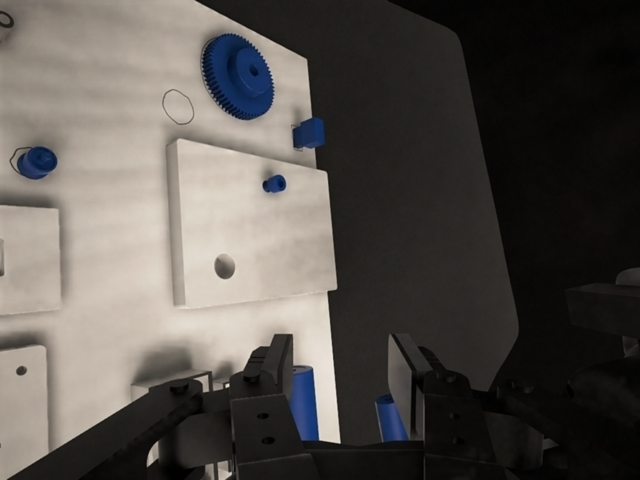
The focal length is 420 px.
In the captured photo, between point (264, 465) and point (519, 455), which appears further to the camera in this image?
point (519, 455)

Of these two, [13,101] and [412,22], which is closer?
[13,101]

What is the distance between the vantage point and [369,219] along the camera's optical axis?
18.02 inches

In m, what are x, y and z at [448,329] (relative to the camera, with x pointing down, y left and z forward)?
(0.124, -0.178, 0.581)

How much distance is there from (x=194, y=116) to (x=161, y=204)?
70mm

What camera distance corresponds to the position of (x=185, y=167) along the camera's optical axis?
263 mm

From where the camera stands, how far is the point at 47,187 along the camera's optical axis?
0.702 feet

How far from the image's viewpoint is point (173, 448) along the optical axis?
0.105 meters

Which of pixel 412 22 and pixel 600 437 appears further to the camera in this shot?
pixel 412 22

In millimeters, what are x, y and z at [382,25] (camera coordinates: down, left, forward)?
(-277, -81, 541)

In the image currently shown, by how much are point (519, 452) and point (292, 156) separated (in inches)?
11.64

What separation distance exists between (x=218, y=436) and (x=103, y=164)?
0.186m

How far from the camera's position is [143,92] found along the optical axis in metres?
0.262

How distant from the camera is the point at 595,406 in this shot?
0.249m

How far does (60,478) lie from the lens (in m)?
0.075

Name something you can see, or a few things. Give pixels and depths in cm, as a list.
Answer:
- large blue gear [237, 92]: 30.9 cm

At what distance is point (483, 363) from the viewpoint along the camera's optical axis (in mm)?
666

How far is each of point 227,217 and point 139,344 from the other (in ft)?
0.315
